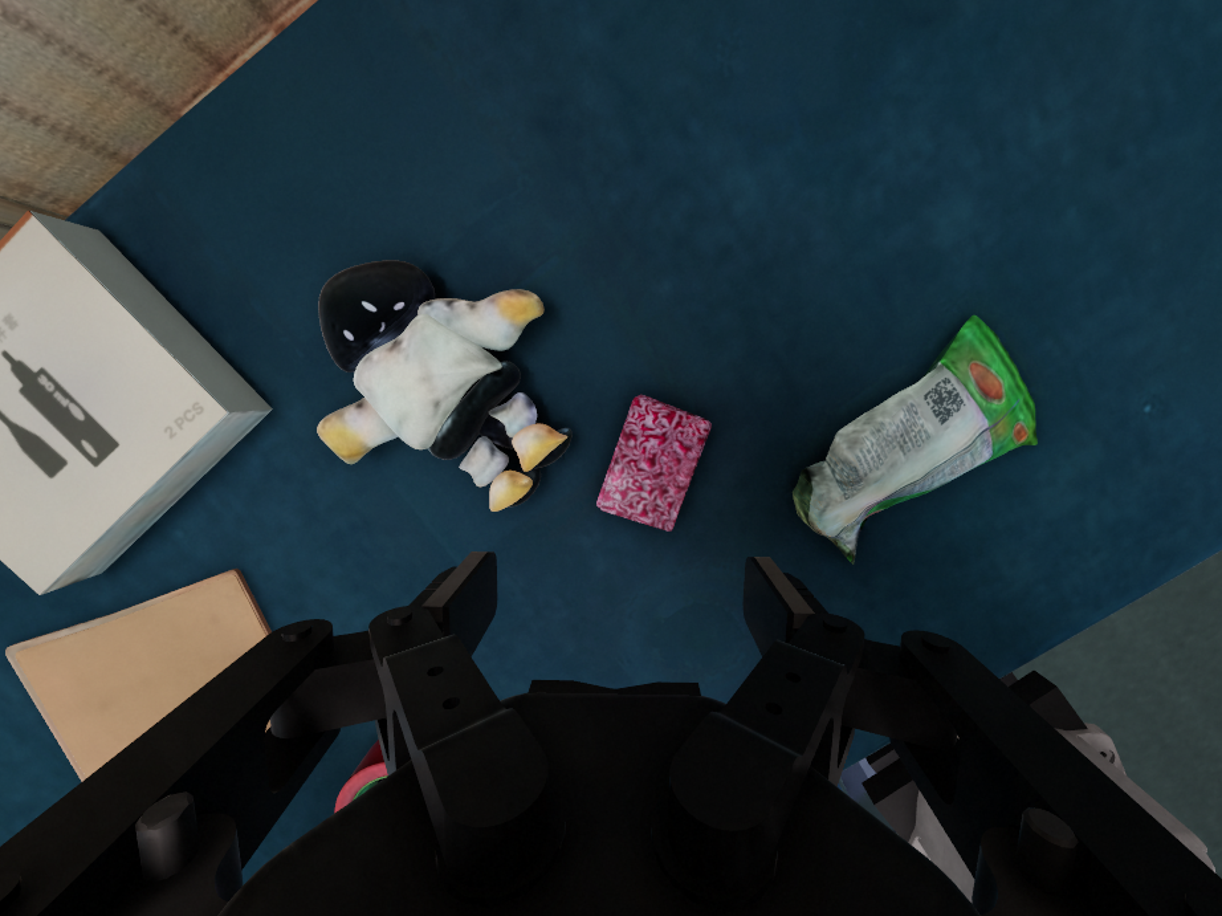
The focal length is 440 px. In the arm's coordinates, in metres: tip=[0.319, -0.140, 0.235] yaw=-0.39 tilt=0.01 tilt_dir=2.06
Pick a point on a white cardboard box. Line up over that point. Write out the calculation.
White cardboard box: pixel (57, 330)
Going straight down, the gripper lands at: (627, 471)
Offset right in the picture ≈ -0.377 m
Offset up in the picture ≈ 0.092 m
Picture right, in the arm's axes = (cos(yaw), sin(yaw)) = (cos(-0.39), sin(-0.39)) = (0.925, -0.380)
Picture up, in the arm's axes = (-sin(yaw), cos(yaw)) = (0.380, 0.925)
Move = offset right * picture right + offset up * picture up = -0.377 * (0.925, -0.380) + 0.092 * (0.380, 0.925) = (-0.314, 0.228) m
New position = tip + move = (0.319, -0.140) + (-0.314, 0.228) = (0.005, 0.088) m
Distance to move = sqrt((-0.314)^2 + 0.228^2) = 0.388 m
Lined up before moving (within 0.02 m)? 0.388 >= 0.02, so no
